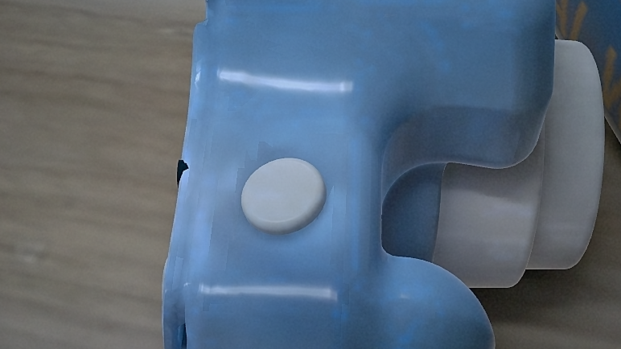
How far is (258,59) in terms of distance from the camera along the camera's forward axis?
88mm

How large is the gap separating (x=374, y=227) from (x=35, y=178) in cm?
8.6

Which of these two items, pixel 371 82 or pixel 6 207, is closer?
pixel 371 82

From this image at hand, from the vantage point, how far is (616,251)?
0.423 feet

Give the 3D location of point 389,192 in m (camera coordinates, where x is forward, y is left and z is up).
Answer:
(0.099, -0.009, -0.002)

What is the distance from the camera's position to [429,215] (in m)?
0.102

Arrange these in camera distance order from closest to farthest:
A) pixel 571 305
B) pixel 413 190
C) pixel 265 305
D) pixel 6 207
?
pixel 265 305 → pixel 413 190 → pixel 571 305 → pixel 6 207

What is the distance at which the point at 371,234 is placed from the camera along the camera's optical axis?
7.8 centimetres

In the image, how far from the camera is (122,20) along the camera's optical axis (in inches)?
6.60

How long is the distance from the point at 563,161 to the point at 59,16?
10.5 cm

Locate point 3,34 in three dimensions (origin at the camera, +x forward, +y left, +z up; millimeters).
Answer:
(169, 57, 26)

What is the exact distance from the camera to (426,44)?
84mm

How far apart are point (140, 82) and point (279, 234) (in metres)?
0.088

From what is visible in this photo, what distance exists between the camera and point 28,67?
16.3cm

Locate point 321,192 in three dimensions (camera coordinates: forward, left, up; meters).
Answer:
(0.078, -0.001, -0.002)

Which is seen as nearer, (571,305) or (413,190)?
(413,190)

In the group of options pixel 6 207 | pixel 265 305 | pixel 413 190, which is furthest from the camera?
pixel 6 207

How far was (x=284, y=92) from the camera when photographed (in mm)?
86

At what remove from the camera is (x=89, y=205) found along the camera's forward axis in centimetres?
14.3

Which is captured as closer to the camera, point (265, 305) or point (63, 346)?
point (265, 305)

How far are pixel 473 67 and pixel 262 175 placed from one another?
23 mm

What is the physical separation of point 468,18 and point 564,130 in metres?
0.028
